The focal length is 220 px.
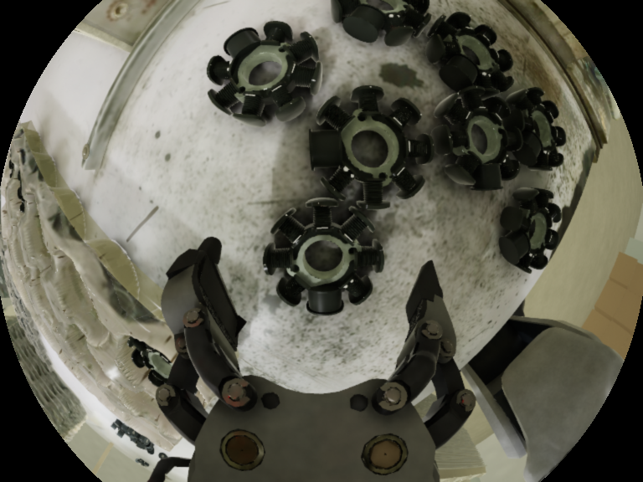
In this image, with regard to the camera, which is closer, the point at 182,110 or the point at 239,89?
the point at 239,89

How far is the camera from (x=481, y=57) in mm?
115

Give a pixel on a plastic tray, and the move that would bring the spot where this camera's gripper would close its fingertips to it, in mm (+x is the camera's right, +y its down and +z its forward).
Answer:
(100, 361), offset (-250, 124, 7)

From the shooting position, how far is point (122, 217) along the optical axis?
172mm

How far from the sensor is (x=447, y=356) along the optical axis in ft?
0.229

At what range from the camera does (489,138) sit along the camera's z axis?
138 mm

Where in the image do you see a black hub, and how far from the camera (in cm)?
(325,284), 16.3 cm

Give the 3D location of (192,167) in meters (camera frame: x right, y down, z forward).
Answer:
(-0.109, -0.062, 0.160)

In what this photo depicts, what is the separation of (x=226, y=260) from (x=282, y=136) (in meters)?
0.112

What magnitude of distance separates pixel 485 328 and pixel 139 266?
1.293ft

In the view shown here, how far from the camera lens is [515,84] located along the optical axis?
0.128 m

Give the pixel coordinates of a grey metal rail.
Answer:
(99, 147)

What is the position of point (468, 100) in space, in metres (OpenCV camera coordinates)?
(0.115, -0.110, 0.125)

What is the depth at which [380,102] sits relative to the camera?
0.146 meters

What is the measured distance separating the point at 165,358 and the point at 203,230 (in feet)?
0.401

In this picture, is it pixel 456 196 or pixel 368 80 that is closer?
pixel 368 80

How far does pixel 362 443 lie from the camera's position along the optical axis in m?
0.043

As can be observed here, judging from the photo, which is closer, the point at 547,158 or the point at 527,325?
the point at 547,158

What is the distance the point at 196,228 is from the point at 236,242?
0.132 feet

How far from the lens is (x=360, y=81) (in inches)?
5.56
